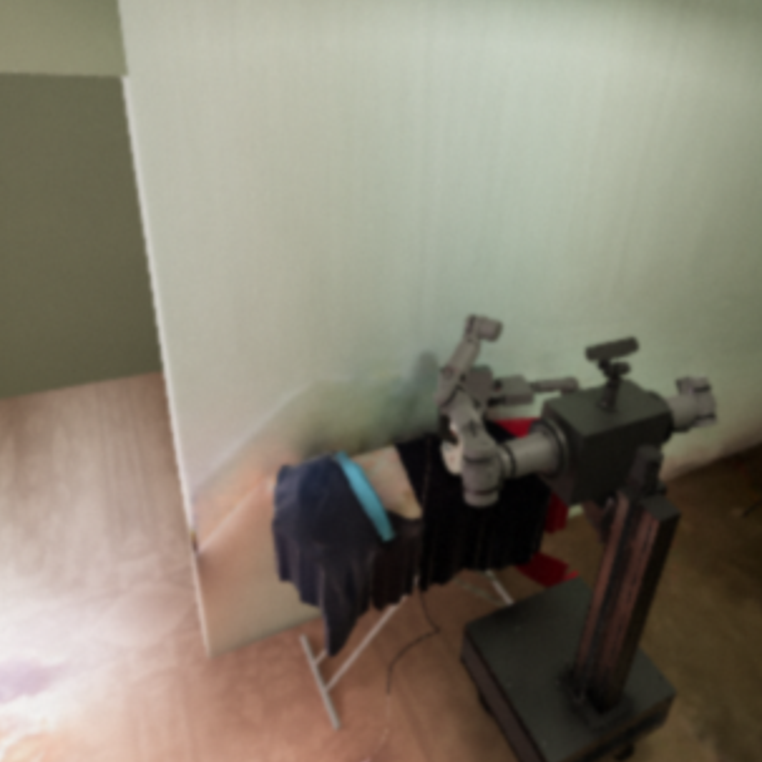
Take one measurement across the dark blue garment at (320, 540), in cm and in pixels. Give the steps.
True size ≈ 54.3 cm
Opposite edges: (282, 465), (359, 615)
Size in pixels = √((359 - 282)² + (615 - 465)²) = 169 px
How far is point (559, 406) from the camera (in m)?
1.69
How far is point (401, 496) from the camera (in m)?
2.04
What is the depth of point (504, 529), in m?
2.21
